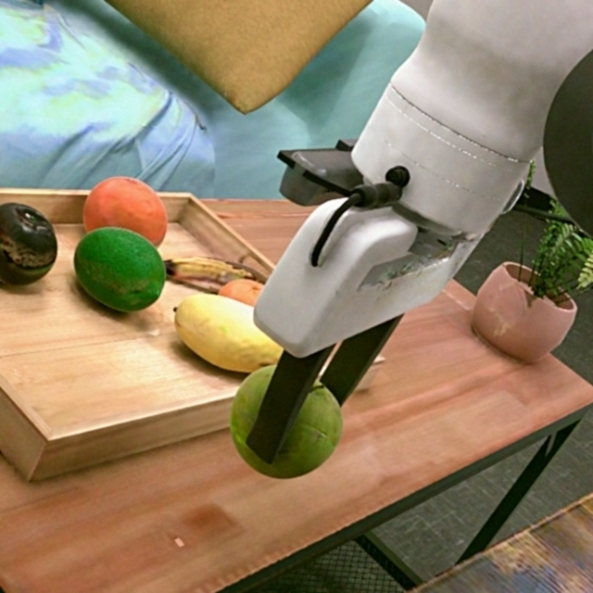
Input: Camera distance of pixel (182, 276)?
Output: Looking through the camera, pixel (182, 276) is about 93.1 centimetres away.
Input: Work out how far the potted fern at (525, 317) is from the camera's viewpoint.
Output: The scene depth at the potted fern at (525, 317) is 116.4 centimetres.
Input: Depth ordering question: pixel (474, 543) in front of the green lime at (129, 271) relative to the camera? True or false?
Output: False.
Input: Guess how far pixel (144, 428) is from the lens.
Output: The estimated depth of pixel (144, 428) from the camera is 67.5 centimetres.
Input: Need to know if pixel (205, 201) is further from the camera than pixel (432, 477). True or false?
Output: True.
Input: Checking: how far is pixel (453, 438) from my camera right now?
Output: Pixel (453, 438) sits 94.5 centimetres from the camera.
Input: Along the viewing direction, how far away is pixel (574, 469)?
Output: Relative to the camera, pixel (574, 469) sits at a depth of 223.8 centimetres.
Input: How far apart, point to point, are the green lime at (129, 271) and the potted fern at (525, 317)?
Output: The green lime at (129, 271) and the potted fern at (525, 317) sit about 54.5 centimetres from each other.
